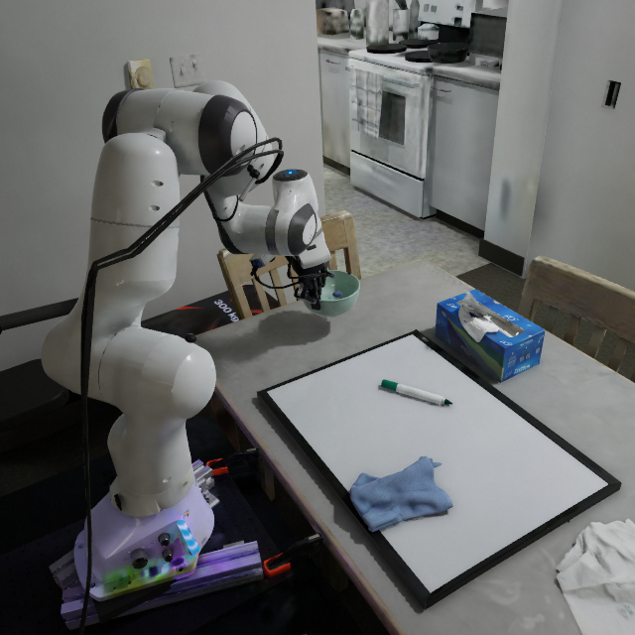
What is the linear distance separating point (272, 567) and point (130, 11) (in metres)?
1.715

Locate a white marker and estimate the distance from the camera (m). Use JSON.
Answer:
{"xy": [428, 397], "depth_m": 1.282}

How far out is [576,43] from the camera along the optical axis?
8.350ft

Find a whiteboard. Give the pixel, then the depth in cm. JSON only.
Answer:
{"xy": [491, 512], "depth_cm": 104.7}

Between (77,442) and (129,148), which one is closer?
(129,148)

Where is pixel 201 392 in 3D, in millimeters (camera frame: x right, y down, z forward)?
(-146, 94, 782)

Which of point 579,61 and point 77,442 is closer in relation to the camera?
point 77,442

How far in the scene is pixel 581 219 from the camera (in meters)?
2.803

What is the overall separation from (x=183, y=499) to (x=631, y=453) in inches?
32.41

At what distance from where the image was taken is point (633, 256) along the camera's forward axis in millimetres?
2638

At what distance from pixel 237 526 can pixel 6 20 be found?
1581 millimetres

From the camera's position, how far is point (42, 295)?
217.3cm

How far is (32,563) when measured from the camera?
104.0cm

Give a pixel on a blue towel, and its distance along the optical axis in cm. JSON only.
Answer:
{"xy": [370, 504], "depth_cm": 104.5}

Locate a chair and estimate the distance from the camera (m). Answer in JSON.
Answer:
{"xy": [603, 308], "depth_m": 1.436}

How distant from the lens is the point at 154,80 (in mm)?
2052

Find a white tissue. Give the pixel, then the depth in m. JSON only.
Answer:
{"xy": [475, 324], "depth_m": 1.368}

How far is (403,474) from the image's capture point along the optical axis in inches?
41.86

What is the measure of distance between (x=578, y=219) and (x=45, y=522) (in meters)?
2.521

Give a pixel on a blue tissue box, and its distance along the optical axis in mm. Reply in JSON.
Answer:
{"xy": [510, 350], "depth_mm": 1318}

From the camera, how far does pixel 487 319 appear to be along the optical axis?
139.1 centimetres

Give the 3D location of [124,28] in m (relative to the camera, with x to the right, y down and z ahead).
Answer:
(-0.603, -0.903, 1.936)

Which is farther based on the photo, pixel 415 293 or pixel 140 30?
pixel 140 30
